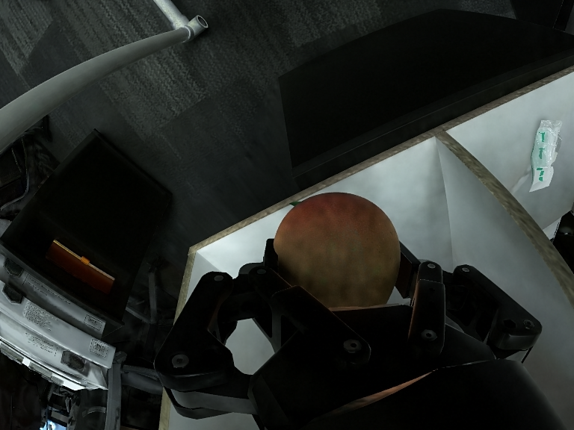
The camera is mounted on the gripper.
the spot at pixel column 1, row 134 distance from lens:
0.121m
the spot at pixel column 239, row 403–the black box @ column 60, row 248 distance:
0.628m
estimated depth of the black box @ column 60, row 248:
0.453m
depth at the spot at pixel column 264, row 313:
0.117m
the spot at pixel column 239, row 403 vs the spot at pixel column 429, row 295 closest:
the spot at pixel column 239, row 403
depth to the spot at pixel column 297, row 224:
0.132m
